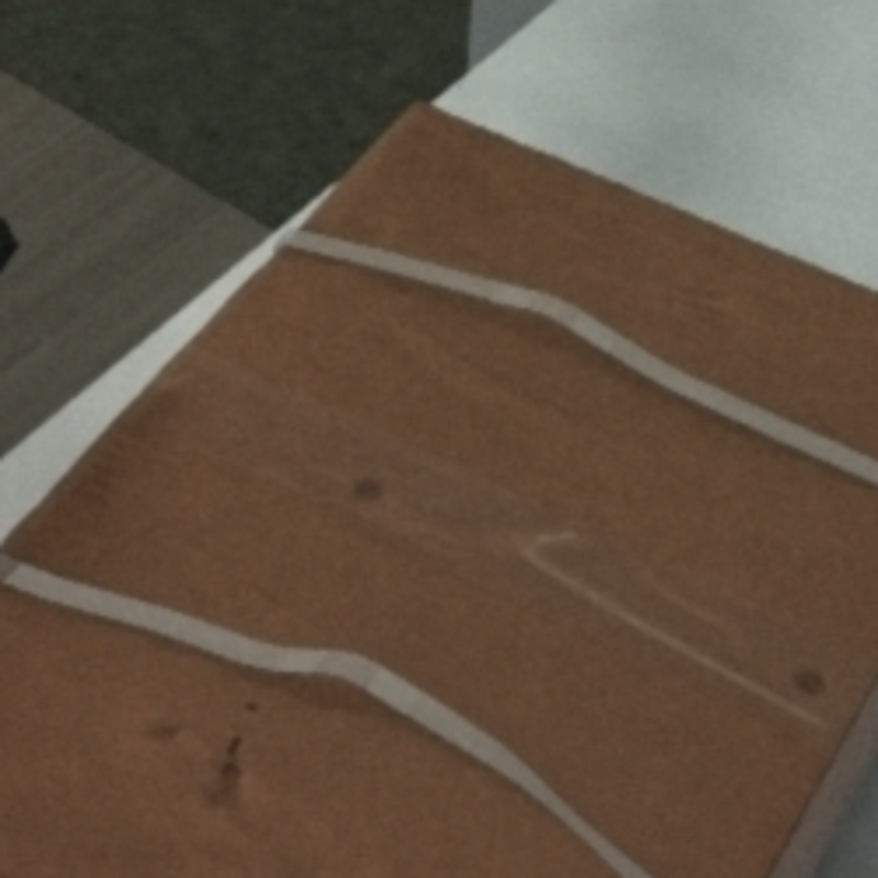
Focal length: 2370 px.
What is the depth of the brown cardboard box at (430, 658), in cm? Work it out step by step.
True size ≈ 29.8 cm
Edges: (70, 468), (818, 864)
Apparent size = √((818 − 70)² + (864 − 468)²) = 846 px
Distance from the camera = focal length × true size ÷ apparent size = 2370 × 29.8 ÷ 846 = 83.5 cm
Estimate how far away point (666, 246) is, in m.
0.959
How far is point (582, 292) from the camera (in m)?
0.937
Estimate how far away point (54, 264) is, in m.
2.160
